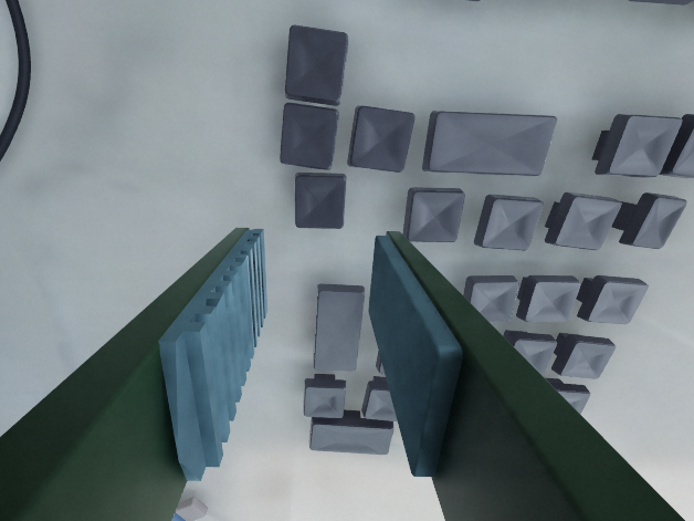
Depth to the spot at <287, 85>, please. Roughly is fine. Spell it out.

eight centimetres

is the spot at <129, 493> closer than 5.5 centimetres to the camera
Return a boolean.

true

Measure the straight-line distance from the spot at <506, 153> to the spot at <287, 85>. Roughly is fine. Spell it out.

six centimetres

